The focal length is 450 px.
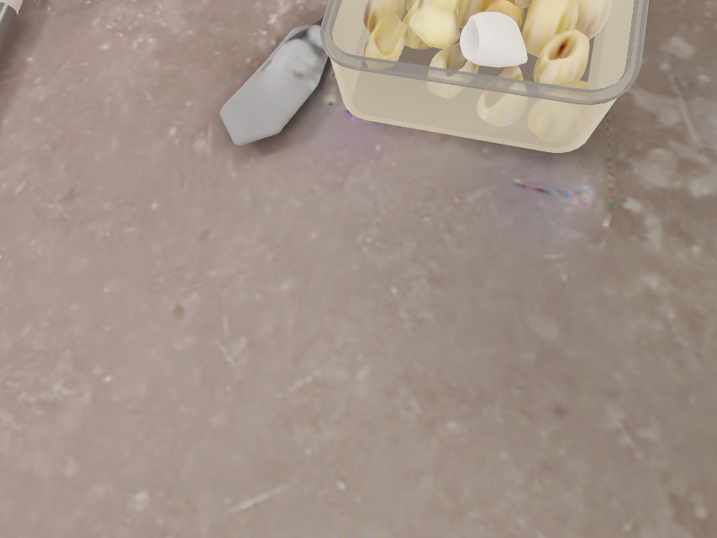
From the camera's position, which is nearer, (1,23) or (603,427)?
(603,427)

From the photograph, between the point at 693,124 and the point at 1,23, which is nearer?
the point at 693,124

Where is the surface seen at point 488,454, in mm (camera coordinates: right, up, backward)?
(21, -30, -73)

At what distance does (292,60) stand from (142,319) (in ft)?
0.192

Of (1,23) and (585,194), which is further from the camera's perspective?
(1,23)

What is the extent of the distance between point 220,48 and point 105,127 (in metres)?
0.031

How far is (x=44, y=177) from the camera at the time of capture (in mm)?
100

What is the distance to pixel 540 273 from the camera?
0.080 m

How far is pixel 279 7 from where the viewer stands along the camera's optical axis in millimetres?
106

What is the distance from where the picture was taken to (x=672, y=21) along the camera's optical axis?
0.301ft

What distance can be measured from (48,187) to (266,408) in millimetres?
68

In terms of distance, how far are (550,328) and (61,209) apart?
0.100 meters

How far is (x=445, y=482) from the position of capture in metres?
0.072

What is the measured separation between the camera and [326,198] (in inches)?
3.53

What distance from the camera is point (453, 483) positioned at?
0.236 feet

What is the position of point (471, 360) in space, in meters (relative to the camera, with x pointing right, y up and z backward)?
(0.019, -0.016, -0.077)

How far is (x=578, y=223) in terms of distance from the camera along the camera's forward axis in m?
0.082
